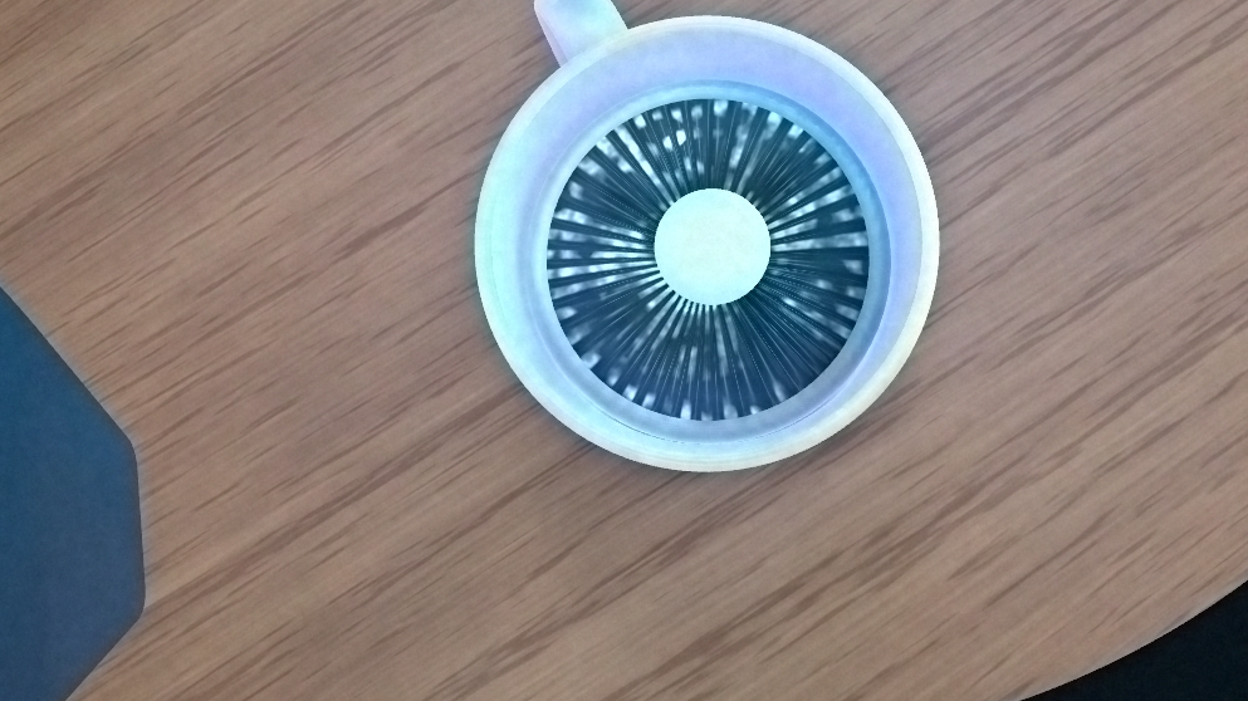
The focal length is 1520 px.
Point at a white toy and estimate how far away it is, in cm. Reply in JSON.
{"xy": [755, 273], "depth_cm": 16.7}
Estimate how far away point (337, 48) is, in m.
0.224
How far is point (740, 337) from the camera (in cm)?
18.1
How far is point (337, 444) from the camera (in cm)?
21.1
